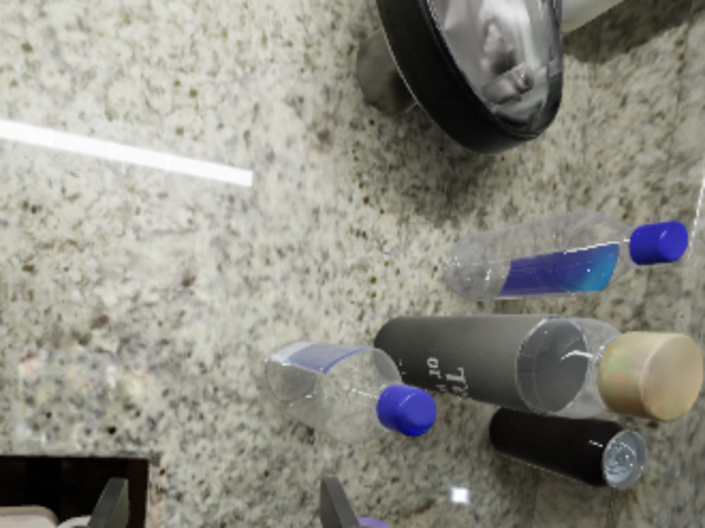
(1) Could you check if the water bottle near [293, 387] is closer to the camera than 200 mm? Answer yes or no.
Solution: No
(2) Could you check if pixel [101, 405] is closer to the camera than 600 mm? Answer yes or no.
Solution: Yes
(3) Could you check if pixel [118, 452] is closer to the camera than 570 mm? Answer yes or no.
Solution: Yes
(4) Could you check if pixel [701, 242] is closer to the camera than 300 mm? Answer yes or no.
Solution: No
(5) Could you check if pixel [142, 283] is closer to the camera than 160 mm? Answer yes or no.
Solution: No
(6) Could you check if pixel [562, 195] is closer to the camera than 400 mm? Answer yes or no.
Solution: No
